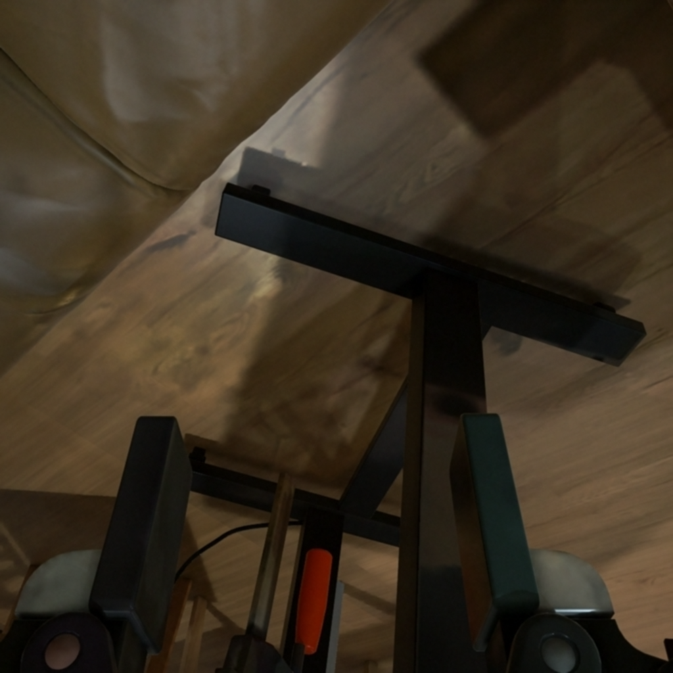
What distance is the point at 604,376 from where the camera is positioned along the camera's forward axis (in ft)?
3.827

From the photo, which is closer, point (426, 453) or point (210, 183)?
point (426, 453)

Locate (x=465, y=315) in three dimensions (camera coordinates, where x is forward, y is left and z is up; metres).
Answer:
(0.887, -0.179, 0.030)

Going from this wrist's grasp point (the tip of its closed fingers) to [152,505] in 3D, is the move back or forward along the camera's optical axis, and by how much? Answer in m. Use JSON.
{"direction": "back", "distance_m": 0.025}

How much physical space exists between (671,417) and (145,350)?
1.017 meters

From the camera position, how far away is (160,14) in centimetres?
39.9

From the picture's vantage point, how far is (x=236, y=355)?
1.238 meters

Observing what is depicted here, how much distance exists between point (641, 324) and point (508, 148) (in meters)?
0.353

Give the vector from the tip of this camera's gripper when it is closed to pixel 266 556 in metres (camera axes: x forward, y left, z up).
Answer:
(0.324, 0.047, -0.138)

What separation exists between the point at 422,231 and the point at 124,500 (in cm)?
93.3

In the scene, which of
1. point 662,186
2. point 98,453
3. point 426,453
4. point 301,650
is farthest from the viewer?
point 98,453

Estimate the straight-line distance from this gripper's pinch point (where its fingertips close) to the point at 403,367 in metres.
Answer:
1.085

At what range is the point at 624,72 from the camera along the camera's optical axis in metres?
0.815

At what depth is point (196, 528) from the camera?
1689mm

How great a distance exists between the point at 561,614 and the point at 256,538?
5.519 feet

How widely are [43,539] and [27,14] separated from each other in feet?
5.708

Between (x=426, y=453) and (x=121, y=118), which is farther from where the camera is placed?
(x=426, y=453)

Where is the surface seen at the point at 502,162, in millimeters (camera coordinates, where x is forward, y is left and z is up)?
(914, -236, 248)

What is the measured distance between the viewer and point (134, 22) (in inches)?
15.85

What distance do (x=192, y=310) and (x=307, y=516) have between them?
0.523 m

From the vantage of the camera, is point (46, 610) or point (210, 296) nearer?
point (46, 610)

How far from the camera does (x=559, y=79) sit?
830 mm

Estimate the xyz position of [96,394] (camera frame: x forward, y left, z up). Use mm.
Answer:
(1366, 510, -124)

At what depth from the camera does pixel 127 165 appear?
0.486 metres

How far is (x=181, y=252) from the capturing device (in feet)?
3.568

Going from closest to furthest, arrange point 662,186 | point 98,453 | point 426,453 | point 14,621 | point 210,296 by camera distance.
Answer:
1. point 14,621
2. point 426,453
3. point 662,186
4. point 210,296
5. point 98,453

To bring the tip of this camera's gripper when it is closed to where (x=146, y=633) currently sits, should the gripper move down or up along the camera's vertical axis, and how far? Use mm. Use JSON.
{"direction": "down", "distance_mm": 29}
